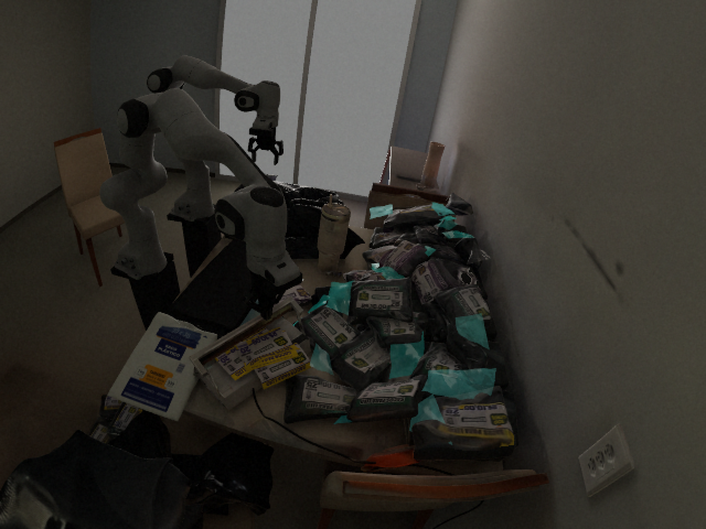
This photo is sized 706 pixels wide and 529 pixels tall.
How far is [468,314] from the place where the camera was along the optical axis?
3.119 ft

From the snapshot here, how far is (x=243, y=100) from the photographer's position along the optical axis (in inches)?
45.67

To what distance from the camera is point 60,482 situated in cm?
33.8

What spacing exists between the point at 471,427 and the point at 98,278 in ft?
8.223

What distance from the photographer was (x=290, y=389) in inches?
33.02

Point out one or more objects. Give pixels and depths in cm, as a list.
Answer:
- dark grey pack (299, 403): 79.7 cm
- black pack (466, 405): 71.3 cm

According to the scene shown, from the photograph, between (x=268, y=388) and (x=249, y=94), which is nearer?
(x=268, y=388)

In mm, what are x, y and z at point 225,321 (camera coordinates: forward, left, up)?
(1003, 390, -174)

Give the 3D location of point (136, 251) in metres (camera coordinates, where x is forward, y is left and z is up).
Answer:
(1.061, 0.768, 0.045)

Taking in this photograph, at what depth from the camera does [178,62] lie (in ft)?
3.567

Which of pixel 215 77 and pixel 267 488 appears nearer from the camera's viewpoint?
pixel 267 488

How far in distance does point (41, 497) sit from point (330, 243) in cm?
110.0

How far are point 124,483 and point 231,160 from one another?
0.721 meters

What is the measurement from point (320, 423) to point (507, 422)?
1.483ft

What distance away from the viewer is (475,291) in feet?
3.380

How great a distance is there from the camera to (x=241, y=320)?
1029mm

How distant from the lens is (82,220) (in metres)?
1.864

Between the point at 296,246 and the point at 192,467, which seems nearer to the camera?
the point at 192,467
